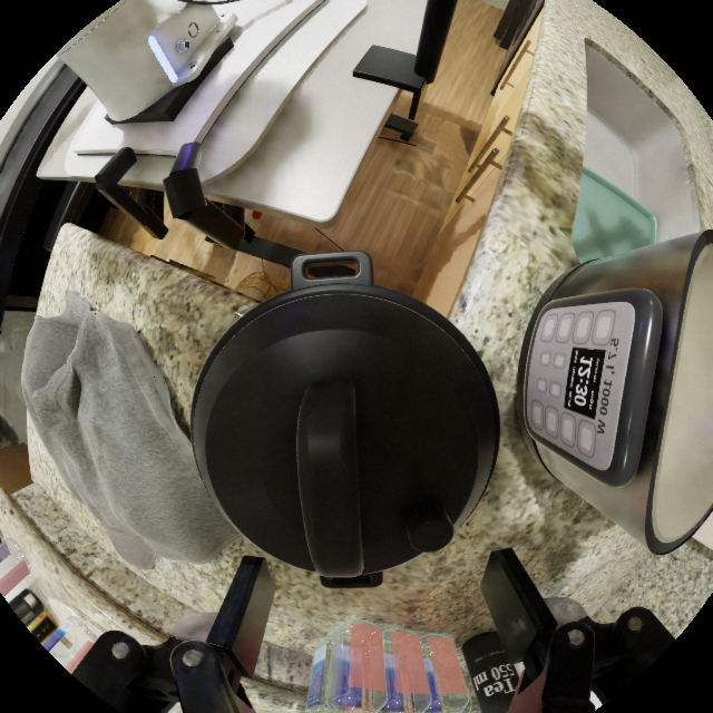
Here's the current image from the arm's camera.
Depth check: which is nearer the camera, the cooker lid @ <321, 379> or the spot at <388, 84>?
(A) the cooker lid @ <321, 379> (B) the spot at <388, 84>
(A) the cooker lid @ <321, 379>
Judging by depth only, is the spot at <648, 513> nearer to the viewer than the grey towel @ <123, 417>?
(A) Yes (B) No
(A) Yes
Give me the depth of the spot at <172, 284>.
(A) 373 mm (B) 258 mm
(B) 258 mm
